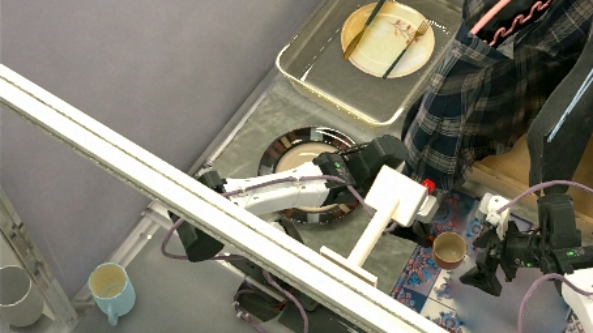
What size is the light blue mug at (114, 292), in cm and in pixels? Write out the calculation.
Actual size ≈ 10.5 cm
Opposite edges: (99, 266), (126, 312)
Size in pixels = sqrt((126 - 99)^2 + (312 - 266)^2) = 53 px
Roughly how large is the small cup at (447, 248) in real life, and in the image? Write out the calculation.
Actual size ≈ 6.8 cm
Opposite edges: (445, 232), (450, 270)
Size in pixels = sqrt((450 - 445)^2 + (270 - 232)^2) = 38 px
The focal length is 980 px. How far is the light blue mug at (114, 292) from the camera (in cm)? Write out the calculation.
Distance = focal length * actual size / size in pixels = 980 * 10.5 / 53 = 194.2 cm
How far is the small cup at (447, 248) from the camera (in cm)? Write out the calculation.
Distance = focal length * actual size / size in pixels = 980 * 6.8 / 38 = 175.4 cm
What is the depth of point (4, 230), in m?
1.492
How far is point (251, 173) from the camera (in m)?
2.028
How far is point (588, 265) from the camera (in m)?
1.519
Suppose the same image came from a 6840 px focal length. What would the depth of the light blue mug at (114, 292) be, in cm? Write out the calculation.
Distance = focal length * actual size / size in pixels = 6840 * 10.5 / 53 = 1355.1 cm
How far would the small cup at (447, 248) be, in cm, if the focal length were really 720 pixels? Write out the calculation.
Distance = focal length * actual size / size in pixels = 720 * 6.8 / 38 = 128.8 cm
